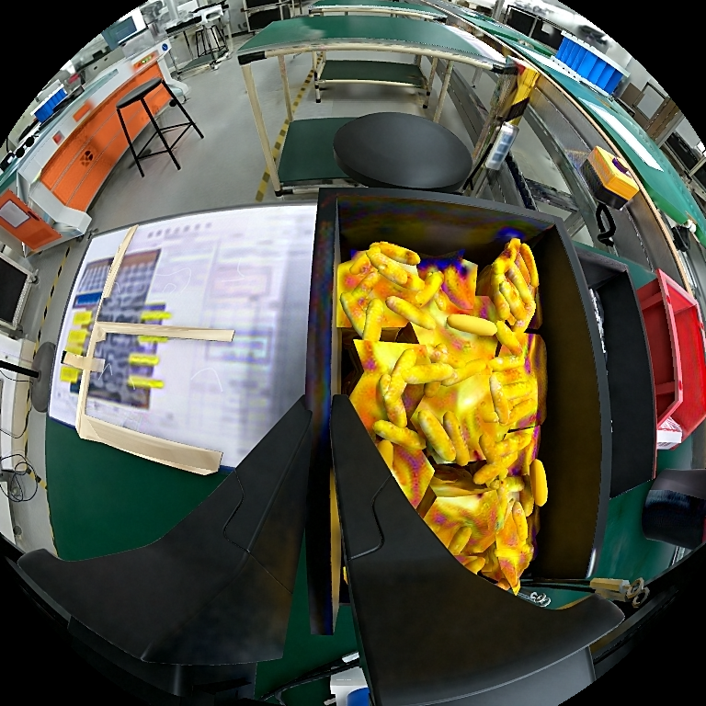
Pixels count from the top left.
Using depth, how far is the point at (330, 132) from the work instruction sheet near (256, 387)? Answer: Roughly 1.400m.
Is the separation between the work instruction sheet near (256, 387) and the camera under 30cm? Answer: yes
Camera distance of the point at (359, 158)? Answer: It's 0.500m away.
